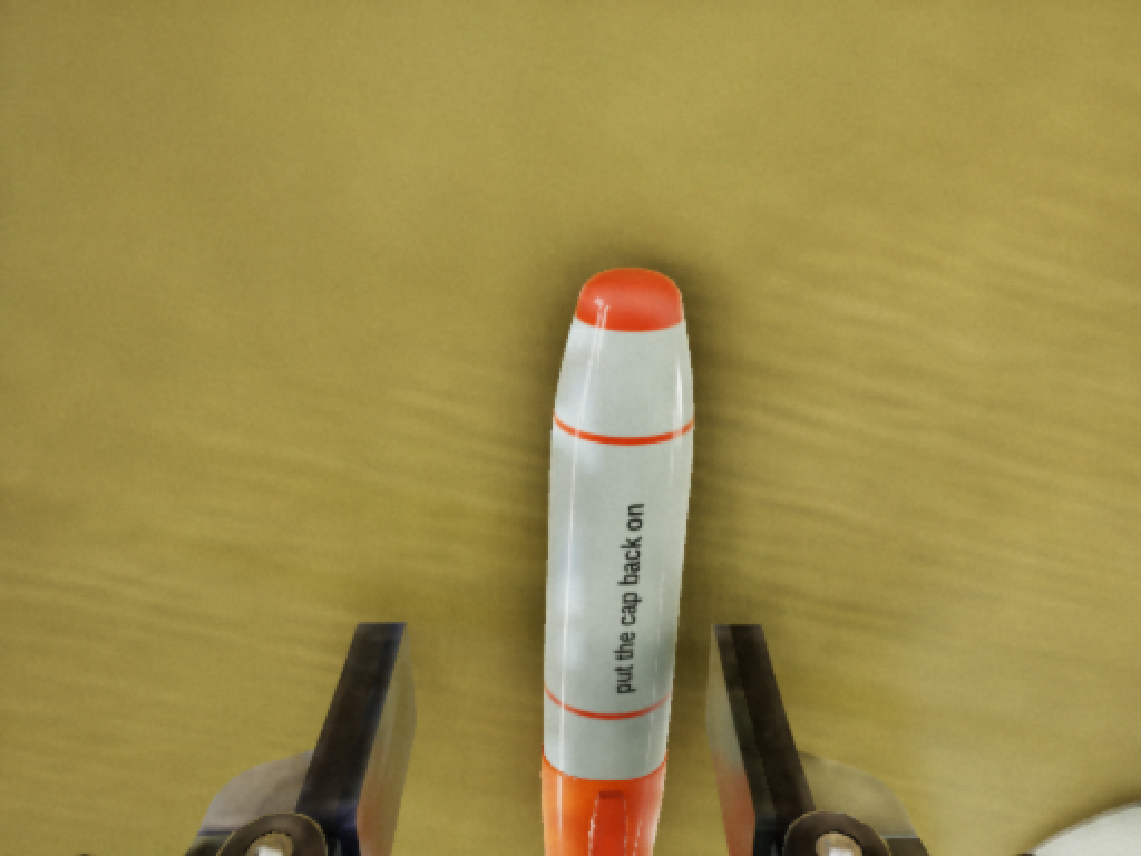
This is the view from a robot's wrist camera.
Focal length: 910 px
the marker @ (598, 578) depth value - 5.2 in
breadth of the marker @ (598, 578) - 0.8 in
